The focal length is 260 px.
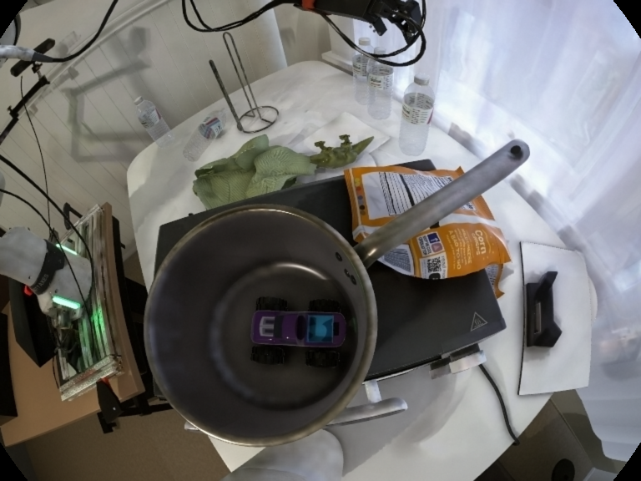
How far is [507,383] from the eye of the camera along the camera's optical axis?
31.2cm

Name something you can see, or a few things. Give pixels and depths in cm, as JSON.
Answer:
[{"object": "purple toy car", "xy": [280, 330], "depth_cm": 16.7}, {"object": "water bottle", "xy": [417, 97], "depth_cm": 40.3}, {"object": "green dinosaur", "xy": [326, 162], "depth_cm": 51.6}, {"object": "black plastic bracket", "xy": [537, 306], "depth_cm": 34.1}, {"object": "white board", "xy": [537, 374], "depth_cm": 30.1}]

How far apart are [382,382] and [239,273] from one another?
28.2 cm

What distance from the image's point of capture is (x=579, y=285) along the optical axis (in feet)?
1.14

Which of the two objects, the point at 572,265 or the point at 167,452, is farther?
the point at 167,452

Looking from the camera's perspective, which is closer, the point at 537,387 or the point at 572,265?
the point at 537,387

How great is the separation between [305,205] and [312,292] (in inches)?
3.75

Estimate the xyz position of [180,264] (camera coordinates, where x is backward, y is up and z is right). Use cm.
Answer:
(-17.5, -1.8, -10.4)

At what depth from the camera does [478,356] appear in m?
0.20

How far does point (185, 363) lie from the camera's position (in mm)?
163

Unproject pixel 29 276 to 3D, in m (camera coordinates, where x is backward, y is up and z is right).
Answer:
(-0.290, -0.075, -0.599)

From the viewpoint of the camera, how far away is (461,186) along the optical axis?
147 mm

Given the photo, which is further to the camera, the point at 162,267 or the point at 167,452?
the point at 167,452

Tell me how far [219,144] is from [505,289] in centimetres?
75.7

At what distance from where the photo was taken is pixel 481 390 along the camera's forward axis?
12.55 inches

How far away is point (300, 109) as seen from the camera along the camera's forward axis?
26.50 inches

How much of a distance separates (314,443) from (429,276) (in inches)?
9.92

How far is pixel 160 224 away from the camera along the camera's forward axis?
556 mm
